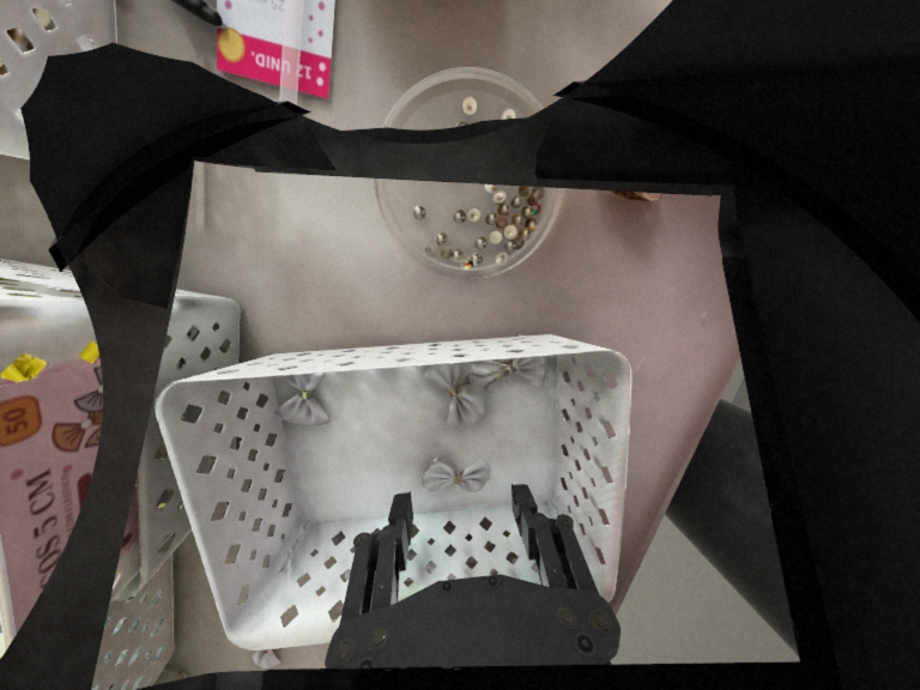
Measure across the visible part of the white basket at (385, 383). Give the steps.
Physical size ≈ 19.1 cm
Edges: (188, 515), (628, 450)
Apparent size = √((628 − 188)² + (515 − 450)²) = 445 px
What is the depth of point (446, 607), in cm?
9.9
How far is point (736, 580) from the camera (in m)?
0.205
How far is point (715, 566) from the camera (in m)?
0.226
